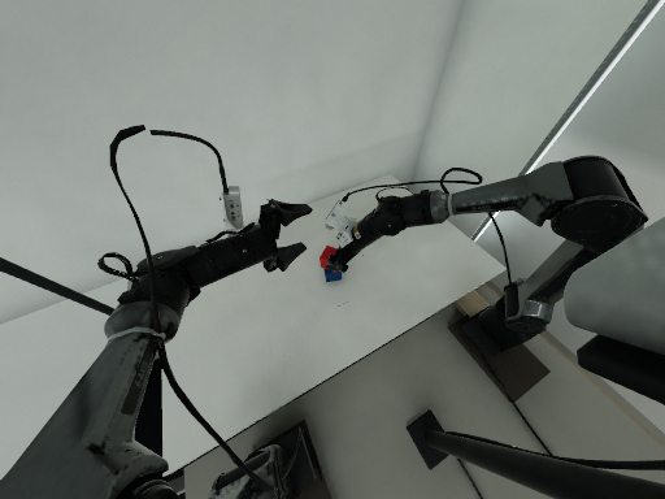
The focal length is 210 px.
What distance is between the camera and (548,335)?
2.862 ft

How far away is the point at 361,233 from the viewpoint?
448 millimetres

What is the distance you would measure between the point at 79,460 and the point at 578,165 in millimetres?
509

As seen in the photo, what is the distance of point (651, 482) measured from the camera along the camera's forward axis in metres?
0.13

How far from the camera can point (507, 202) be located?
0.28 meters

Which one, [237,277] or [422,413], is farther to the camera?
[237,277]

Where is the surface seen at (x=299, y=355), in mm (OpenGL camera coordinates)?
(-85, -270, -536)

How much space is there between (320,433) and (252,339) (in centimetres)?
26.9

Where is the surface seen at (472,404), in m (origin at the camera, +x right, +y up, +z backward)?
(0.328, -0.365, -0.493)

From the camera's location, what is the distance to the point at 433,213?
1.105ft

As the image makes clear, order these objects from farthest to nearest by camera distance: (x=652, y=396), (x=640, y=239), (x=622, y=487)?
(x=622, y=487) > (x=640, y=239) > (x=652, y=396)

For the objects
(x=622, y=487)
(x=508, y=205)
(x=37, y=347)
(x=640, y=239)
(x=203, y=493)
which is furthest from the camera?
(x=37, y=347)

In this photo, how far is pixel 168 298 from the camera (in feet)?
0.73

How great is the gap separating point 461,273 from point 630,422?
0.44m

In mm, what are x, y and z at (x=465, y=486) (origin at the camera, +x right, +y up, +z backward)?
(264, -470, -416)

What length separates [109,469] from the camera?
4.20 inches

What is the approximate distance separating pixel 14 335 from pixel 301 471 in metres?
0.88

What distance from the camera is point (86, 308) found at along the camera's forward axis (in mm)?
634

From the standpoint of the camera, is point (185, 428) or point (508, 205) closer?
point (508, 205)

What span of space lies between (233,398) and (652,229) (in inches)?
25.40

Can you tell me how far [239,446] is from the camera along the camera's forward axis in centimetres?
46.5

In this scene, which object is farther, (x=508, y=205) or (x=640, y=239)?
(x=508, y=205)

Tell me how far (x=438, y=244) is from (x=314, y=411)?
24.34 inches
